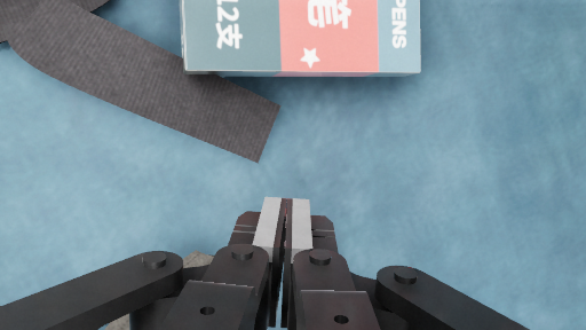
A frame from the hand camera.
the black backpack at (181, 104) distance from viewpoint: 20.6 cm
closest to lens, the point at (537, 218) or the point at (366, 47): the point at (366, 47)
camera proximity the point at (496, 175) vs the point at (63, 324): the point at (63, 324)
depth reading for the point at (496, 234): 24.6 cm
estimated depth of the point at (425, 235): 23.8 cm
depth at the point at (483, 287): 24.6 cm
